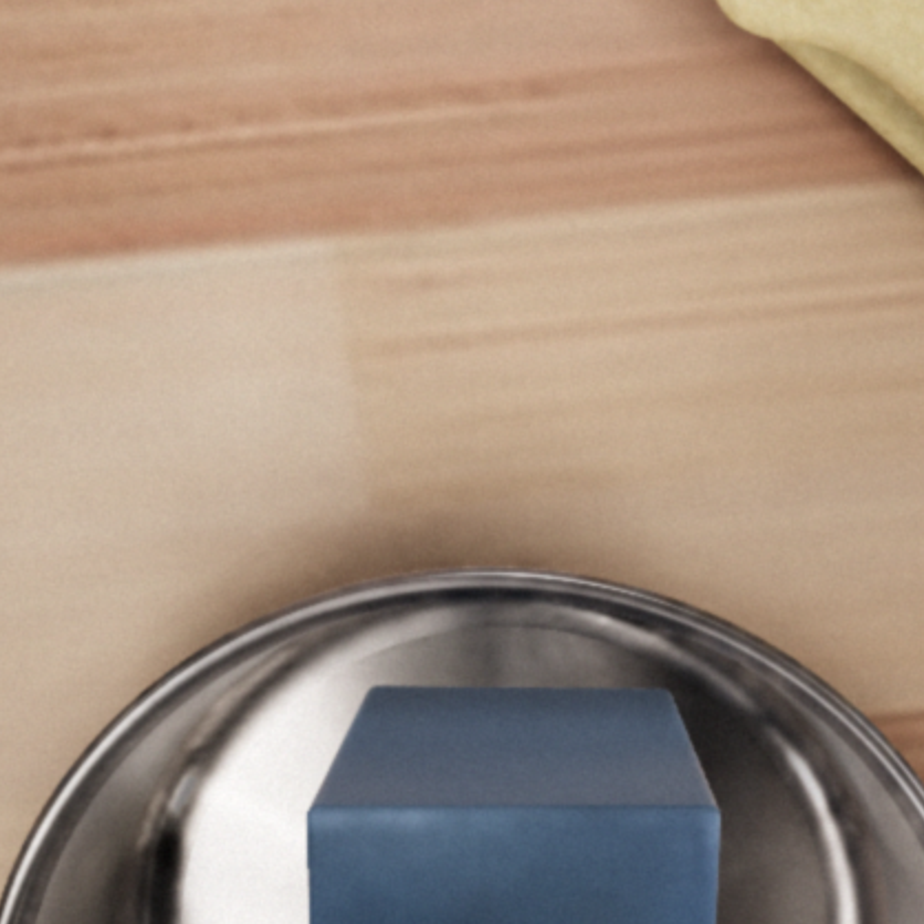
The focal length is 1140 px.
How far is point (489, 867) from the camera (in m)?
0.083
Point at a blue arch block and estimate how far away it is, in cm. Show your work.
Location: (500, 872)
Endpoints: (307, 886), (718, 891)
Apparent size = √((718 - 307)² + (891 - 886)²) = 411 px
Physical size ≈ 3.0 cm
Depth = focal length · physical size / apparent size = 1140 · 3.0 / 411 = 8.3 cm
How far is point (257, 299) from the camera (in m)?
0.125
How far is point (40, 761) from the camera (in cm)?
13.3
